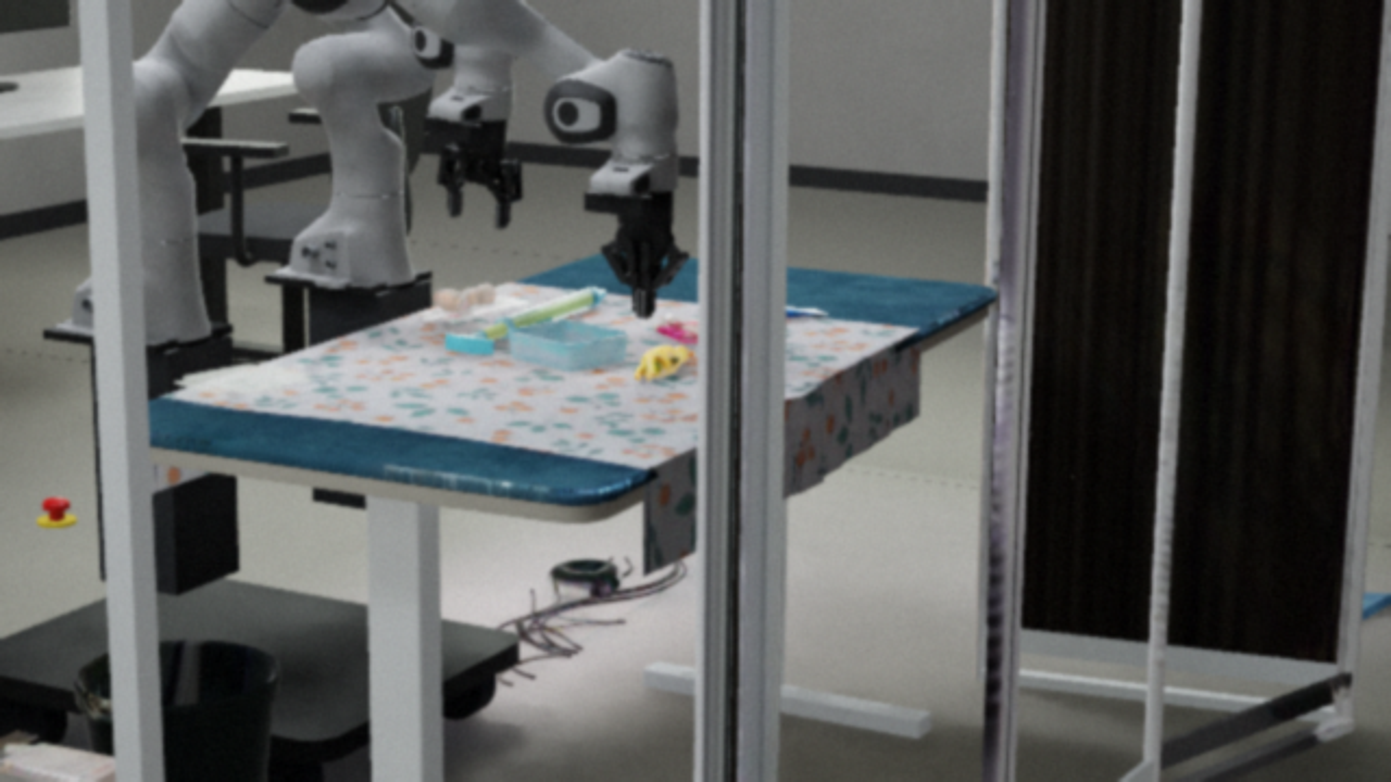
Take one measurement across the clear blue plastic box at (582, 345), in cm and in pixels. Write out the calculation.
True size ≈ 15.7 cm
Edges: (511, 345), (625, 345)
Size in pixels = 625 − 511 = 114 px
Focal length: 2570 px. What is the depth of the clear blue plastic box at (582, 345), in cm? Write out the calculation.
Depth = focal length × true size ÷ size in pixels = 2570 × 15.7 ÷ 114 = 353.9 cm
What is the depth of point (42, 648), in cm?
401.1
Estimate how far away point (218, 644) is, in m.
3.614
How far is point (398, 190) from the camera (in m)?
4.018
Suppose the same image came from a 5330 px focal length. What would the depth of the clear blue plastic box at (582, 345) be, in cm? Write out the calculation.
Depth = focal length × true size ÷ size in pixels = 5330 × 15.7 ÷ 114 = 734.0 cm
